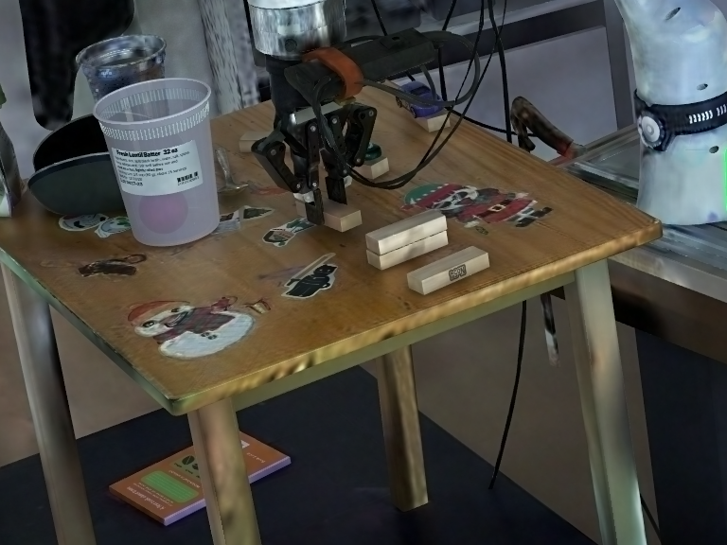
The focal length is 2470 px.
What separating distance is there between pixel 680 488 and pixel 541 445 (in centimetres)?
88.5

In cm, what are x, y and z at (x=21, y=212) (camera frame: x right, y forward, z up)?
(-35.7, 257.3, 6.3)

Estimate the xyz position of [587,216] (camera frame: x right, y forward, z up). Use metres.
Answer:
(0.213, 2.343, 0.054)

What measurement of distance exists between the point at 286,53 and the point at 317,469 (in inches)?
35.88

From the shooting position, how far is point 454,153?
2.537m

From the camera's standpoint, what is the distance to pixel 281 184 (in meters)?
2.362

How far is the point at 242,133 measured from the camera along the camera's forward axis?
2.683m

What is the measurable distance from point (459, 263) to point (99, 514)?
967mm

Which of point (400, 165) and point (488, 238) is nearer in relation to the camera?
point (488, 238)

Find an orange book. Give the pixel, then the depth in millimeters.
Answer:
(183, 488), 3076 millimeters

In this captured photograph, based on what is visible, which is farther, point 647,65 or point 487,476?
point 487,476

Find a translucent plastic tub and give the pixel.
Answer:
[150,124]

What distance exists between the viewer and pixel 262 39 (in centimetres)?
230.4

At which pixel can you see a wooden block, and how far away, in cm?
[457,267], 225.0 cm

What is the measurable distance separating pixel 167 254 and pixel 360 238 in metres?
0.193

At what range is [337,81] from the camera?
2249 mm

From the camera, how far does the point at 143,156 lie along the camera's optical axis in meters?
2.379

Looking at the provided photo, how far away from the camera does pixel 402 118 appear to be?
2.651 meters

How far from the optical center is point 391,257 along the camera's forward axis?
2301mm

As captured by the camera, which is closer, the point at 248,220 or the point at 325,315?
the point at 325,315
